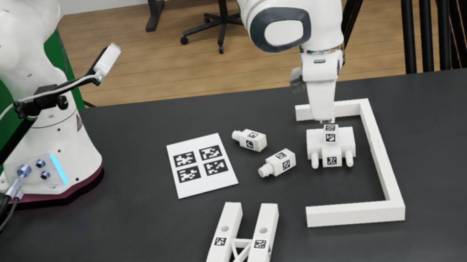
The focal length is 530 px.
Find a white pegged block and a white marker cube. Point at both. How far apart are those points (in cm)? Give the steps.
White pegged block: pixel (331, 150), depth ≈ 109.2 cm
White marker cube: pixel (330, 129), depth ≈ 110.1 cm
Offset in the image plane ≈ 4.3 cm
Depth offset = 110.1 − 109.2 = 0.9 cm
Straight-line distance = √(offset in the image plane² + depth offset²) = √(4.3² + 0.9²) = 4.4 cm
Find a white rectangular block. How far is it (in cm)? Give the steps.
Location: (288, 162)
Opposite edges: (259, 174), (295, 154)
Size in pixels = √((295 − 259)² + (174 − 154)²) = 41 px
Real size ≈ 8.7 cm
Distance = focal length × real size ÷ size in pixels = 530 × 8.7 ÷ 41 = 112.5 cm
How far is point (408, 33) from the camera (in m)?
1.43
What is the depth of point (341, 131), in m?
1.15
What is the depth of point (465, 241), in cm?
87.5
